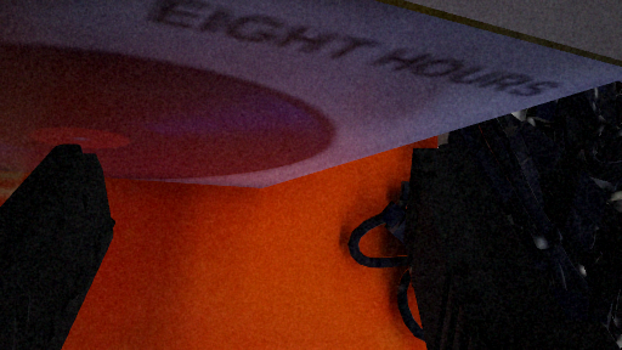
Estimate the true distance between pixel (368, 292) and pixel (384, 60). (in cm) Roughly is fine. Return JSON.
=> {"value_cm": 13}
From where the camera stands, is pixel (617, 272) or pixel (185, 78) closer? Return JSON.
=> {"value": "pixel (185, 78)"}
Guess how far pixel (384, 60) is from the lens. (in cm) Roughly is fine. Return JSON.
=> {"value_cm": 7}
